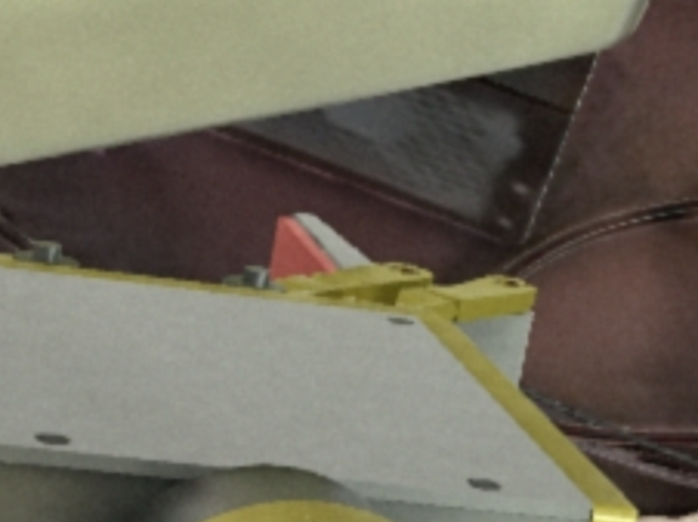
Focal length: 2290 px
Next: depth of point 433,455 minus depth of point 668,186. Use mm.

around -519 mm

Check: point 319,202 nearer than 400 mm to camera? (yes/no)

no

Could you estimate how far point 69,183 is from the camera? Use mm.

around 787 mm

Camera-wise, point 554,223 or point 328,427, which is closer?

point 328,427

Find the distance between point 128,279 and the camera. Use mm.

around 351 mm

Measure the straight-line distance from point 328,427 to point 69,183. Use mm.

around 507 mm

